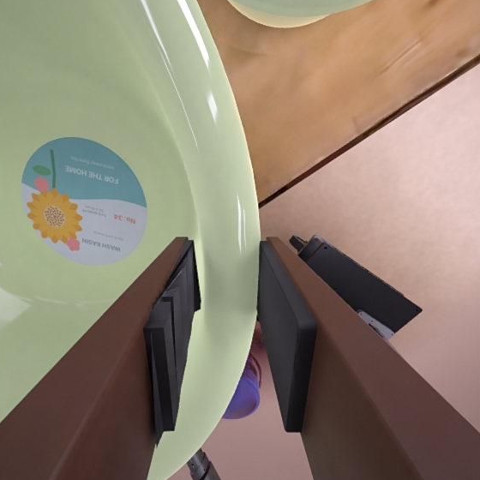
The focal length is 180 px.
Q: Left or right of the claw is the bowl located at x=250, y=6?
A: right
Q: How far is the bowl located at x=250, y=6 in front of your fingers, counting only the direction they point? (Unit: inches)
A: 6.7
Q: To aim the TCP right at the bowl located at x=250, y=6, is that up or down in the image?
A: up
